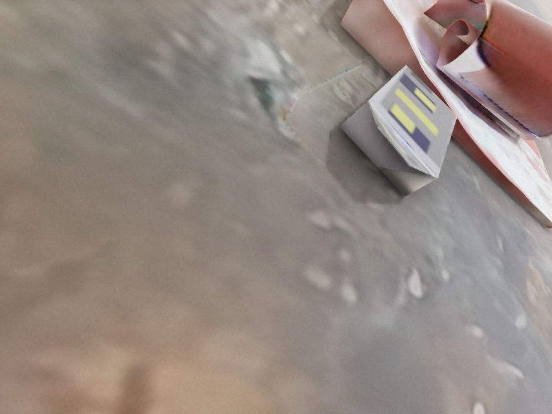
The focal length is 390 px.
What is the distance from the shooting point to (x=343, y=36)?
0.751 feet

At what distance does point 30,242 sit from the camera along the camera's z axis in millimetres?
101

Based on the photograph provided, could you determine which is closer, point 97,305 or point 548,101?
point 97,305

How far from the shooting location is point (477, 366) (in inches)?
6.97

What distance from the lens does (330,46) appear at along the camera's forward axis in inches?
8.54

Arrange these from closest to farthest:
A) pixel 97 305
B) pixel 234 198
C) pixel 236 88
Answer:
pixel 97 305, pixel 234 198, pixel 236 88

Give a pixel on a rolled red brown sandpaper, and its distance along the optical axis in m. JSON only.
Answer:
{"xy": [512, 70], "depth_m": 0.234}

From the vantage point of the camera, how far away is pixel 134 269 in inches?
4.41

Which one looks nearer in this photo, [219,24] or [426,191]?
[219,24]

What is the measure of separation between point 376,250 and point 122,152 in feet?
0.364

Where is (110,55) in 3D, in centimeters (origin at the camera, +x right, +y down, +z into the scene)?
(-5.8, -5.3, 13.6)

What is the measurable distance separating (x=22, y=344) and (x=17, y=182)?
4.2 centimetres

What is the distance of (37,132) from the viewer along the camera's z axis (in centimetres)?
11.2

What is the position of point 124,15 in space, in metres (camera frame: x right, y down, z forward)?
(-0.057, -0.072, 0.146)

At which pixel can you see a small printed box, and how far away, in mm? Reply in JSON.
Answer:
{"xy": [413, 151], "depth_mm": 179}

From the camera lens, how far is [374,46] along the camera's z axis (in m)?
0.232

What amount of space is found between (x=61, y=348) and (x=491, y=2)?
0.262 m

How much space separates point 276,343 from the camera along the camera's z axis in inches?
5.00

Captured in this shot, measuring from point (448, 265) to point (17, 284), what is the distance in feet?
0.598
